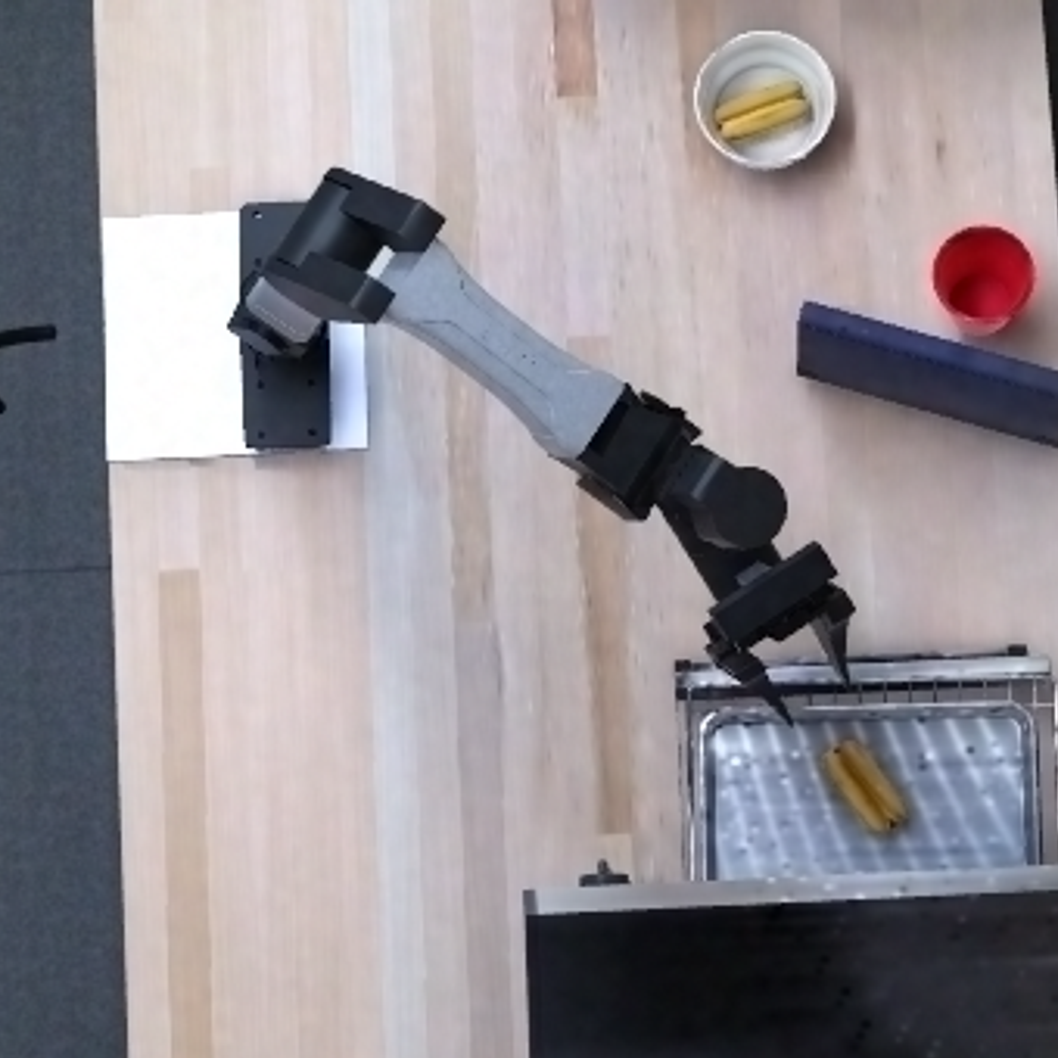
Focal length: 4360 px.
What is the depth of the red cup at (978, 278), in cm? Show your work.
Actual span ≈ 8.1 cm
Opposite edges: (946, 312), (1018, 239)
Span in the image = √((1018 - 946)² + (312 - 239)²) = 103 px
Distance from the camera = focal length · actual span / span in the image = 4360 · 8.1 / 103 = 342.9 cm
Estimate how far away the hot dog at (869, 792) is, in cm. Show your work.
Actual span ≈ 7.5 cm
Opposite edges: (835, 747), (895, 827)
Span in the image = √((895 - 835)² + (827 - 747)²) = 100 px
Distance from the camera = focal length · actual span / span in the image = 4360 · 7.5 / 100 = 327.0 cm
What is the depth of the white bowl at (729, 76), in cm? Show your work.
Actual span ≈ 11.0 cm
Opposite edges: (716, 148), (815, 49)
Span in the image = √((815 - 716)² + (148 - 49)²) = 140 px
Distance from the camera = focal length · actual span / span in the image = 4360 · 11.0 / 140 = 342.6 cm
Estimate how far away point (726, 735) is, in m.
3.262
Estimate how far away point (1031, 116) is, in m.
3.468
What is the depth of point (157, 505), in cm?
342.8
